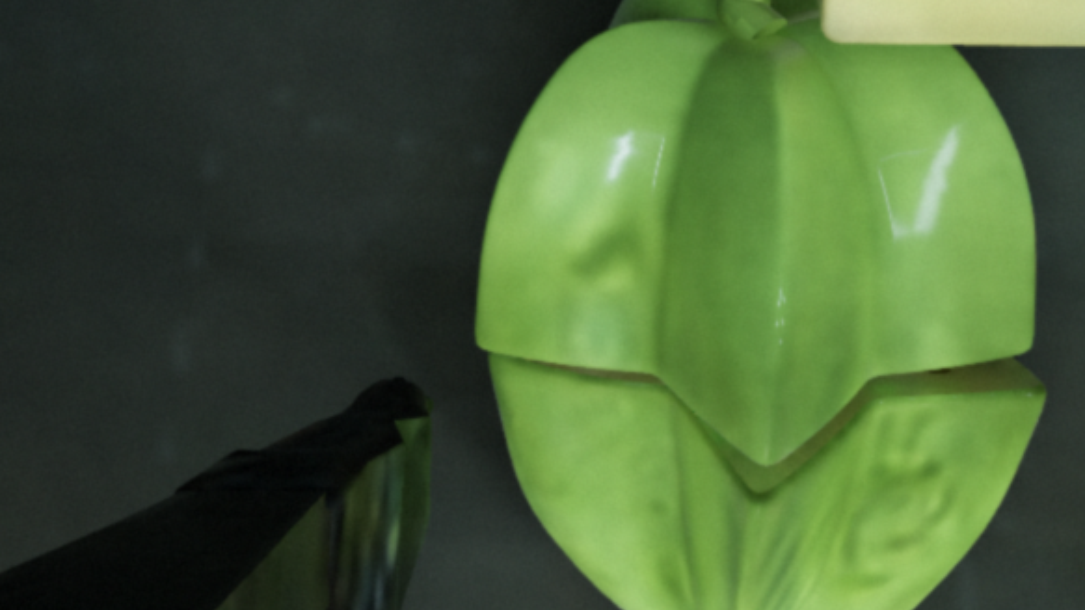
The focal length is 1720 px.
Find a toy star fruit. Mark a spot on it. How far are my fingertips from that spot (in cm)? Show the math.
Where the fingertips would meet: pixel (777, 402), depth: about 15.6 cm
Toy star fruit: pixel (762, 157), depth: about 13.5 cm
Ahead = object depth - fingertip depth = 13.5 - 15.6 = -2.1 cm
Right of the fingertips: about -0.2 cm
Down from the fingertips: about -1.9 cm
Distance = sqrt(ahead^2 + right^2 + down^2) = sqrt((-2.1)^2 + (-0.2)^2 + (-1.9)^2) = 2.8 cm
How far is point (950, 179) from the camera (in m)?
0.14
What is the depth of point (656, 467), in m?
0.17
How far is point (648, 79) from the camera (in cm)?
14.1
